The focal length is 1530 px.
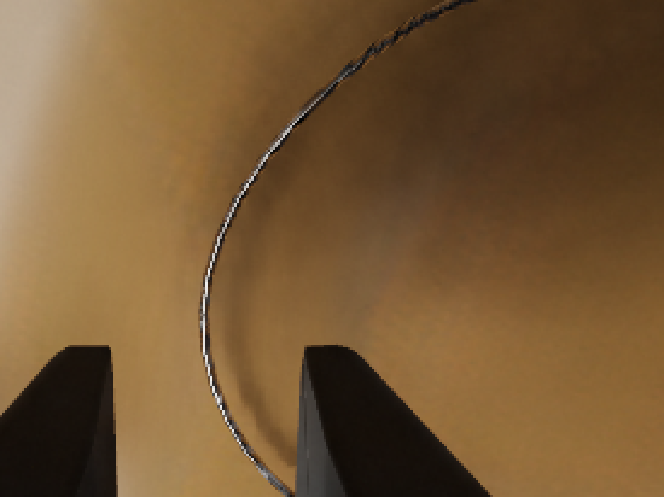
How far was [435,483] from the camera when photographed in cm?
6.9

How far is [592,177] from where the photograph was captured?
0.101m

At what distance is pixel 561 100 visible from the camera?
98 mm

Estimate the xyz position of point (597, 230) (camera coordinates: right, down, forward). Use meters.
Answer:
(0.018, -0.001, 0.104)

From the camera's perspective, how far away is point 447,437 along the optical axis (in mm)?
113

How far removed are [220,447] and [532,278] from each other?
26 mm

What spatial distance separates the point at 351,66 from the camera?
3.61 inches

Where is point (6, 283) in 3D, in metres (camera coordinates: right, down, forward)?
(-0.022, 0.002, 0.102)

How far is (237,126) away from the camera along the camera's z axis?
97 mm

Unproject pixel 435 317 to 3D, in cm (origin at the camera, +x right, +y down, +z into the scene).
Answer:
(0.7, 0.5, 10.7)

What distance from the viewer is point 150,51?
93mm

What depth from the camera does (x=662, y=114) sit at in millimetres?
99

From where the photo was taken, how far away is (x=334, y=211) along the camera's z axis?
10.1cm
